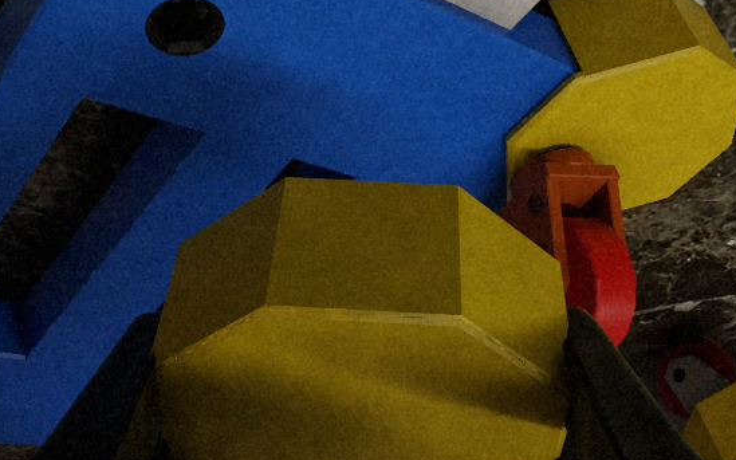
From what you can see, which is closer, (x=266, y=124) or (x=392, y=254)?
(x=392, y=254)

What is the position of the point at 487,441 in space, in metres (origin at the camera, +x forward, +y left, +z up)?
(0.125, -0.015, -0.027)

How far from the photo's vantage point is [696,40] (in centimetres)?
19.3

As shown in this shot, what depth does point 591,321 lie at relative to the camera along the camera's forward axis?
0.128 m

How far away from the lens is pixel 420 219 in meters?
0.121

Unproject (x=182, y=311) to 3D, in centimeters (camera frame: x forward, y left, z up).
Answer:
(12.3, 2.3, -1.0)

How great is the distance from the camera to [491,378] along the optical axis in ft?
0.382

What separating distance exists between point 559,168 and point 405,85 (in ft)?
0.125

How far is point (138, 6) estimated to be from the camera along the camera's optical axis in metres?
0.156

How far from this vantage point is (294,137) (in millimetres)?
190

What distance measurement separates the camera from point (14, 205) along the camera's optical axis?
219mm

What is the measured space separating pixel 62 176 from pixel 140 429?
0.116 meters

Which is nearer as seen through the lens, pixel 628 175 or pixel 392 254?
pixel 392 254

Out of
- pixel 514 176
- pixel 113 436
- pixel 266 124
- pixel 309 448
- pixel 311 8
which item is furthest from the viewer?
pixel 514 176

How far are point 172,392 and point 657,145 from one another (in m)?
0.134

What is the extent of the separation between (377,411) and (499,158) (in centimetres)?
10.1

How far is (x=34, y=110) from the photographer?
0.553 ft
